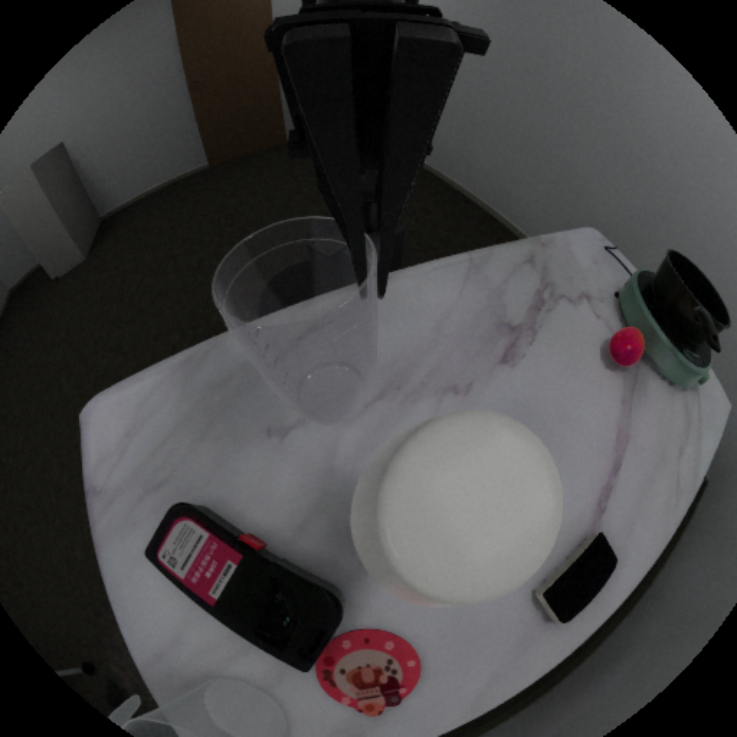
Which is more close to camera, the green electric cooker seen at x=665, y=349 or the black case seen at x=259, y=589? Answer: The black case.
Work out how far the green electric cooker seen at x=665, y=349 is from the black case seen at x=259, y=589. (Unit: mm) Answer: About 703 mm.
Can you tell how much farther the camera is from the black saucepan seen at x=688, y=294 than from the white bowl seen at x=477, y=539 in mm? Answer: About 190 mm.
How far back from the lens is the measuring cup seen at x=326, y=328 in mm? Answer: About 128 mm.
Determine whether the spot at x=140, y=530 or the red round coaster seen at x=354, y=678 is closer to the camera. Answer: The red round coaster seen at x=354, y=678.
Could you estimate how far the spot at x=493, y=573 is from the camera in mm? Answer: About 100 mm.
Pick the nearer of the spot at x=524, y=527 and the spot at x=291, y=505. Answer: The spot at x=524, y=527.
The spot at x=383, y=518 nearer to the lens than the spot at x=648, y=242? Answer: Yes.
